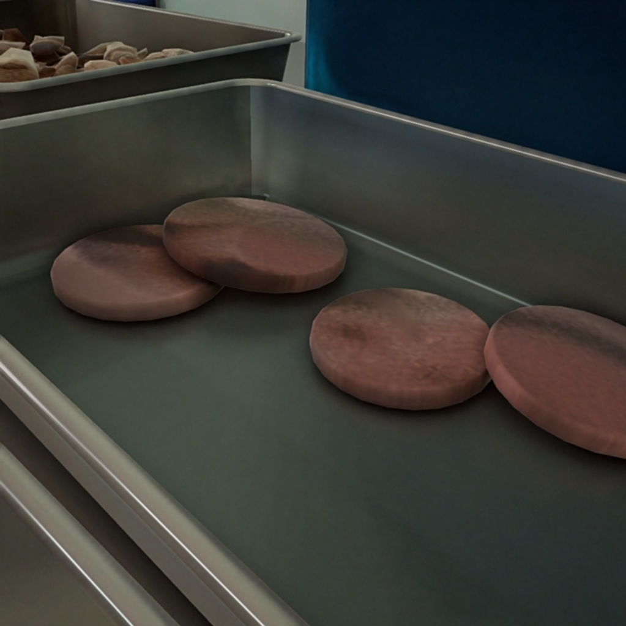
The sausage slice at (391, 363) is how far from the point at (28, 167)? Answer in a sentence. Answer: The estimated distance from the sausage slice at (391, 363) to the point at (28, 167) is 150mm.
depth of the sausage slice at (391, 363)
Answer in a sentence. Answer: The distance from the camera to the sausage slice at (391, 363) is 191mm.
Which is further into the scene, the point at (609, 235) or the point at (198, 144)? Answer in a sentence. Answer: As for the point at (609, 235) and the point at (198, 144), the farther away is the point at (198, 144).
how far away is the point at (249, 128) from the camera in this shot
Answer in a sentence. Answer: The point at (249, 128) is at a depth of 298mm.
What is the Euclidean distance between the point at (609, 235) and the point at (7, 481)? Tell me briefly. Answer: Straight-line distance, the point at (609, 235) to the point at (7, 481): 186mm.
